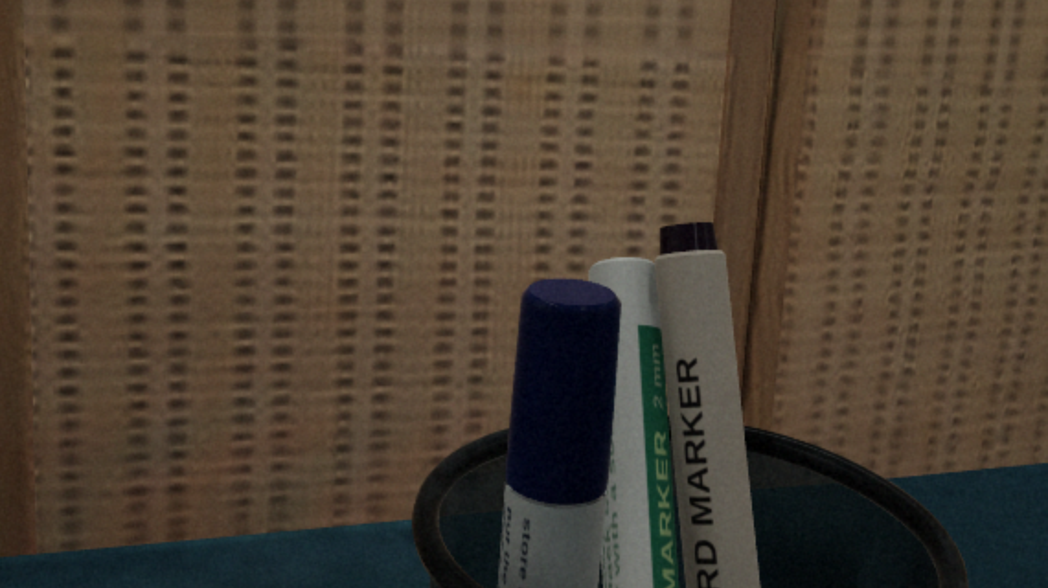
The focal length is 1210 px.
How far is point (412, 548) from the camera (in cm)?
38.0
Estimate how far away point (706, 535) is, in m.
0.225
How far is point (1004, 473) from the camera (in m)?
0.459
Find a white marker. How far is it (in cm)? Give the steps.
Position in the image: (684, 305)
Edge pixels: (671, 437), (744, 430)
Size in the image = sqrt((744 - 671)**2 + (437 - 430)**2) = 73 px
Actual size ~ 1.4 cm
Distance = focal length * actual size / size in the image = 1210 * 1.4 / 73 = 23.2 cm
